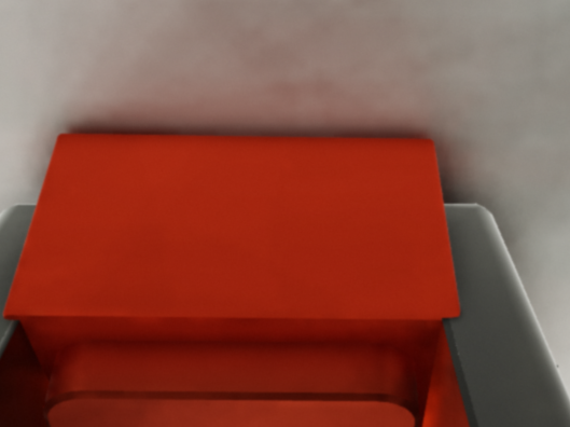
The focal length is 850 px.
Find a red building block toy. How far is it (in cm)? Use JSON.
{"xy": [234, 270], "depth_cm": 6.2}
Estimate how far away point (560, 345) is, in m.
0.10
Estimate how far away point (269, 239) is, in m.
0.06
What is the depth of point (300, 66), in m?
0.07
